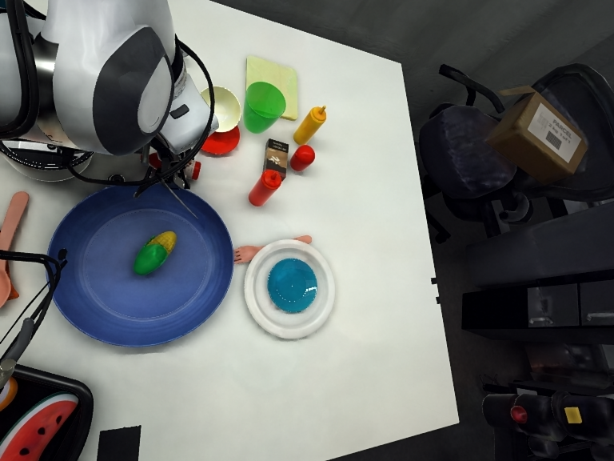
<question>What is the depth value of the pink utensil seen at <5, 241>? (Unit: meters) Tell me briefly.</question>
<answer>0.439 meters or so.</answer>
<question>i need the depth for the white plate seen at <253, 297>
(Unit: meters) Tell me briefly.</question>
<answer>Somewhere near 0.549 meters.</answer>
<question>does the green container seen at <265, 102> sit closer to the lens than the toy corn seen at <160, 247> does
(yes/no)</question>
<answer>no</answer>
